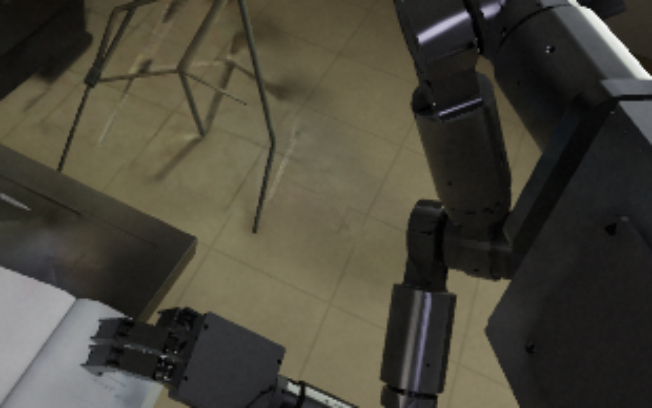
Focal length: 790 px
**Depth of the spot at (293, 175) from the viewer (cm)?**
223.6cm.

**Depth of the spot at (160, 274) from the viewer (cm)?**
106.6cm.

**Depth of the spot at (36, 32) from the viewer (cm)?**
221.0cm.

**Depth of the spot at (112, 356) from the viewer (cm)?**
85.2cm.

